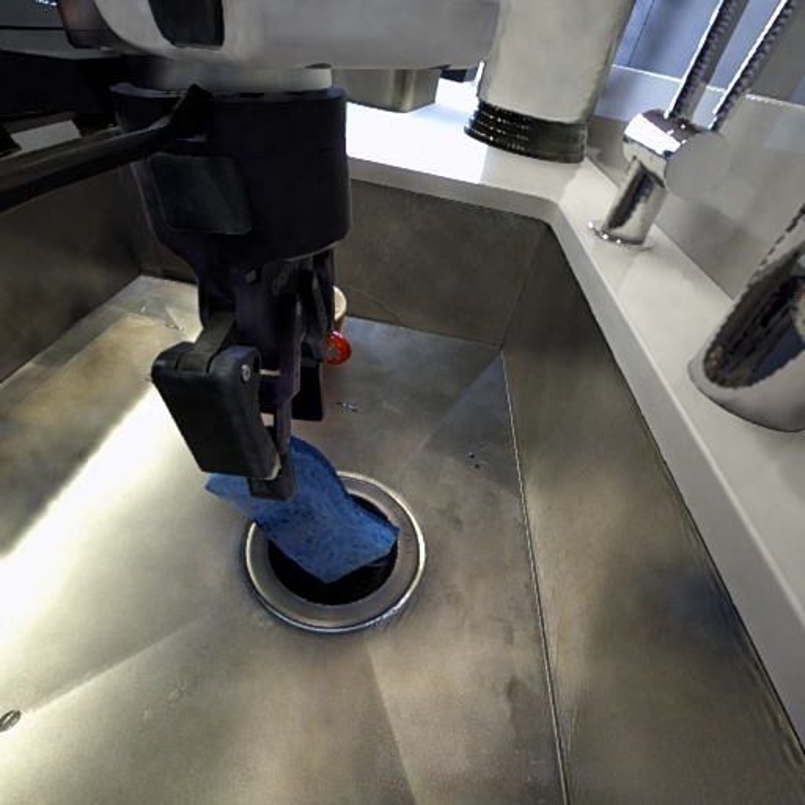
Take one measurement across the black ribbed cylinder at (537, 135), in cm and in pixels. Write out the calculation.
Real size ≈ 15.2 cm
Endpoints: (468, 119), (584, 147)
Size in the image = √((584 − 468)² + (147 − 119)²) = 119 px
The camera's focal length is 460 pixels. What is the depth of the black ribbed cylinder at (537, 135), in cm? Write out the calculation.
Depth = focal length × real size ÷ size in the image = 460 × 15.2 ÷ 119 = 58.8 cm
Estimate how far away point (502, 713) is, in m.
0.25
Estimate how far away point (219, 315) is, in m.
0.16
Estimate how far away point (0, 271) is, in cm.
33.9
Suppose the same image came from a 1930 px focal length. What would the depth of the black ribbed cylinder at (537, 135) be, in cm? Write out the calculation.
Depth = focal length × real size ÷ size in the image = 1930 × 15.2 ÷ 119 = 246.5 cm
